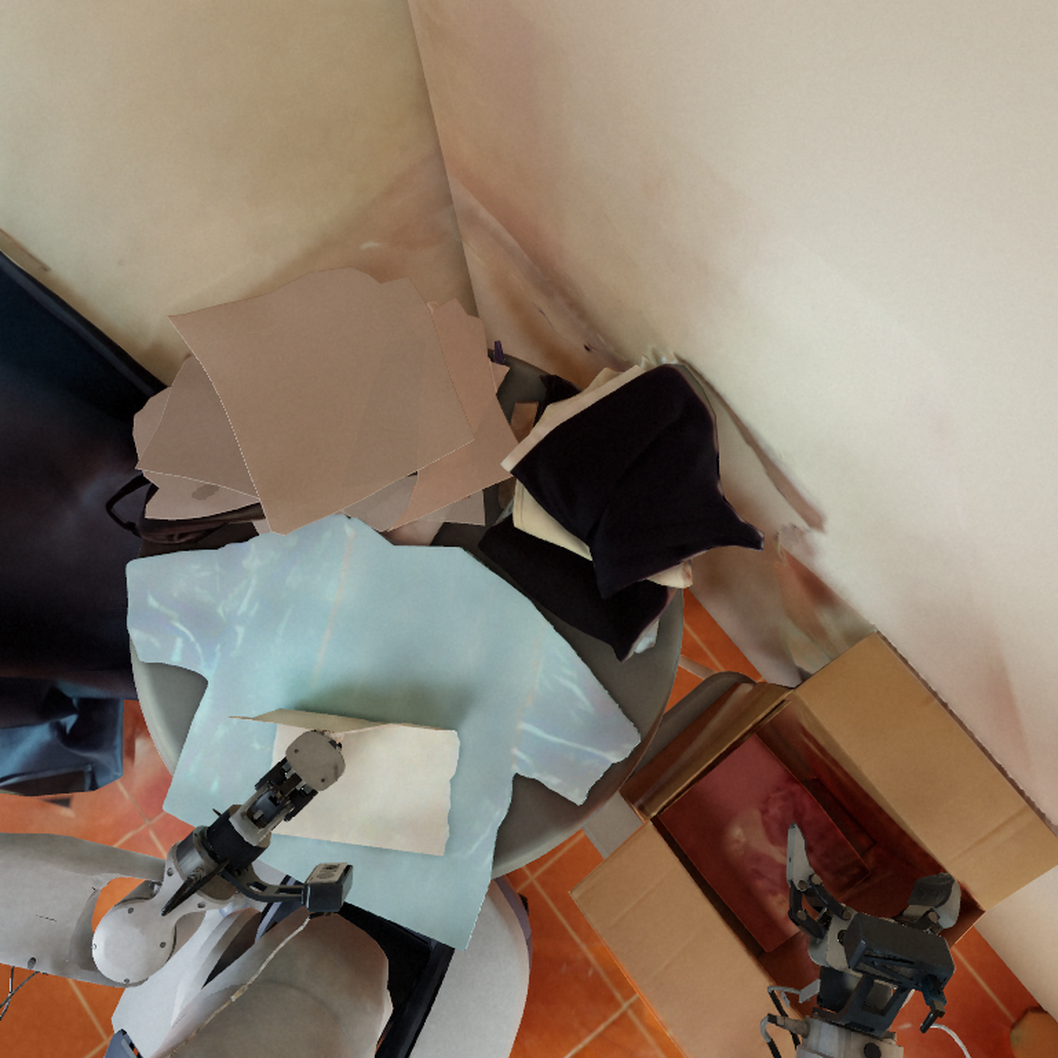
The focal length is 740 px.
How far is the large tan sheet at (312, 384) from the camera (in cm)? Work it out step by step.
Physical size ≈ 29.0 cm
Opposite edges: (231, 424), (435, 326)
Size in pixels = √((435 - 231)² + (424 - 326)²) = 226 px
Distance = focal length × physical size / size in pixels = 740 × 29.0 / 226 = 95.0 cm
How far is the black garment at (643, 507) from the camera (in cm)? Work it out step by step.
Physical size ≈ 20.0 cm
Opposite edges: (599, 399), (668, 568)
Size in pixels = √((668 - 599)² + (568 - 399)²) = 183 px
Distance = focal length × physical size / size in pixels = 740 × 20.0 / 183 = 80.9 cm
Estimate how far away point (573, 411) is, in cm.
82.5
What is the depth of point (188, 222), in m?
0.862
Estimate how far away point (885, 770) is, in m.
0.867
